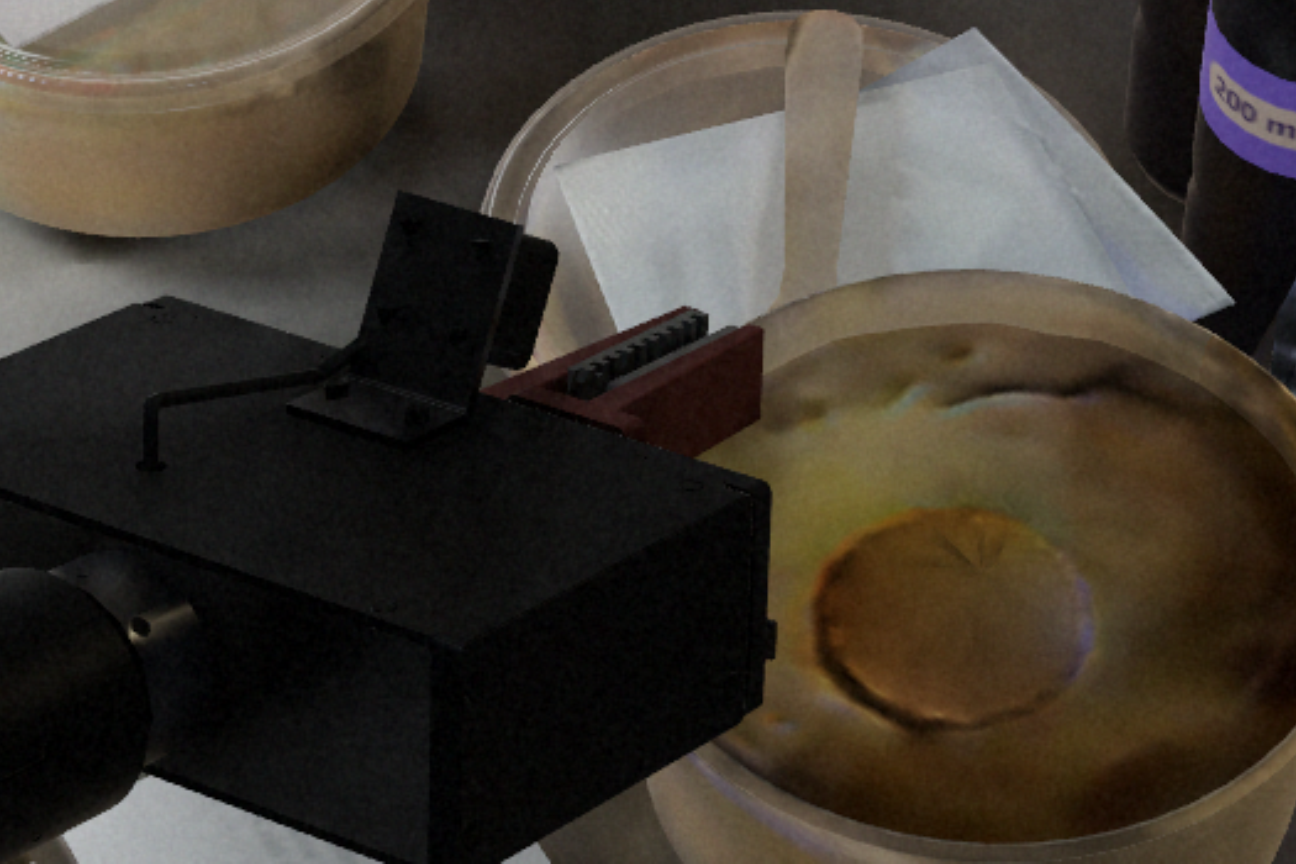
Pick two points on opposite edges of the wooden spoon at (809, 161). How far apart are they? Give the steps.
Physical size ≈ 1.4 cm
Opposite edges: (785, 160), (848, 165)
Size in the image = √((848 − 785)² + (165 − 160)²) = 63 px
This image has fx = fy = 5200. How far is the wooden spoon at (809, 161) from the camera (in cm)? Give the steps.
Depth = focal length × physical size ÷ size in the image = 5200 × 1.4 ÷ 63 = 115.6 cm
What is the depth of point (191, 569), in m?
0.859
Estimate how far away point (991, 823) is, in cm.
93.7
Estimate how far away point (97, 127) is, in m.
1.160
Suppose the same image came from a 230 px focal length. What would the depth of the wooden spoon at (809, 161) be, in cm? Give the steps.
Depth = focal length × physical size ÷ size in the image = 230 × 1.4 ÷ 63 = 5.1 cm
